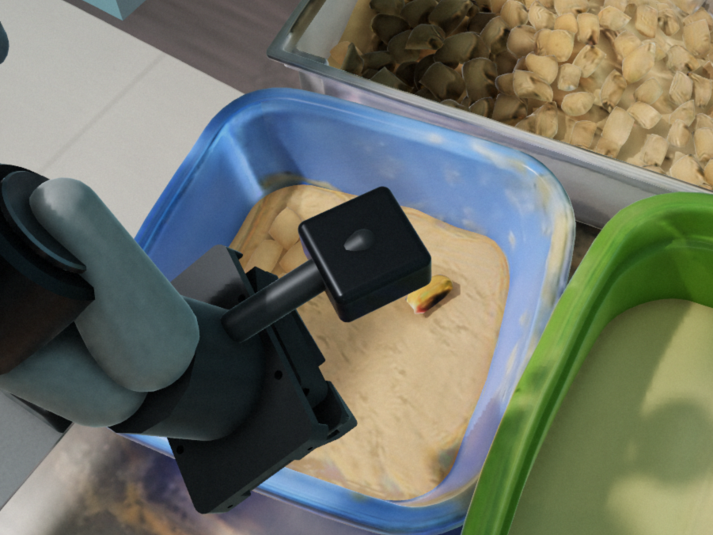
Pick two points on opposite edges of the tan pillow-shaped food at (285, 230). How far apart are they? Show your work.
Physical size ≈ 2.7 cm
Edge pixels: (276, 241), (298, 215)
Size in pixels = √((298 − 276)² + (241 − 215)²) = 34 px
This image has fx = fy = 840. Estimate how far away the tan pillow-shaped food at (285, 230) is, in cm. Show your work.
Depth = focal length × physical size ÷ size in pixels = 840 × 2.7 ÷ 34 = 66.7 cm
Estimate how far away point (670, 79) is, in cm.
73.6
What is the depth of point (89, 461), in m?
0.59
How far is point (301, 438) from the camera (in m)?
0.33
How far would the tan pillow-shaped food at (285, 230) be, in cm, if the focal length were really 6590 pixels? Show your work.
Depth = focal length × physical size ÷ size in pixels = 6590 × 2.7 ÷ 34 = 523.3 cm
